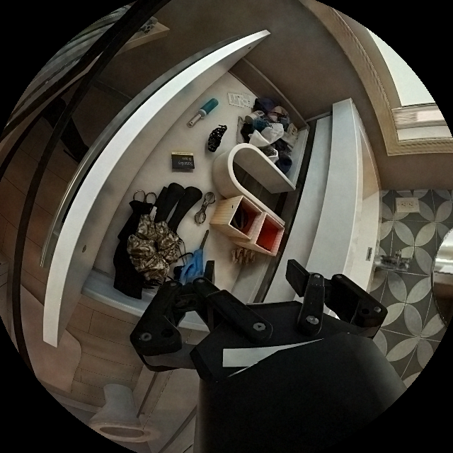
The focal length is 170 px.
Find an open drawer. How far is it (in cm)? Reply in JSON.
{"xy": [97, 197], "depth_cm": 11.0}
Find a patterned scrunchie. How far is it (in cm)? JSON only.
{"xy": [139, 250], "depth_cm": 23.4}
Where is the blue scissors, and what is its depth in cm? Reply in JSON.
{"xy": [197, 258], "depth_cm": 34.2}
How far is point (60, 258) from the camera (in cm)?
8.9
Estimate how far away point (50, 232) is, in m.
0.104
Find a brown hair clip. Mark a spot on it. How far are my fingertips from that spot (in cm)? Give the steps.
Where the fingertips would meet: at (250, 265), depth ≈ 16.5 cm
Brown hair clip: at (236, 254), depth ≈ 40.2 cm
Ahead = object depth - fingertip depth = 40.2 - 16.5 = 23.7 cm
Right of the fingertips ≈ -0.1 cm
Down from the fingertips ≈ 2.8 cm
Total distance = √(ahead² + right² + down²) = √(23.7² + (-0.1)² + 2.8²) = 23.9 cm
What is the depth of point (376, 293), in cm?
42.6
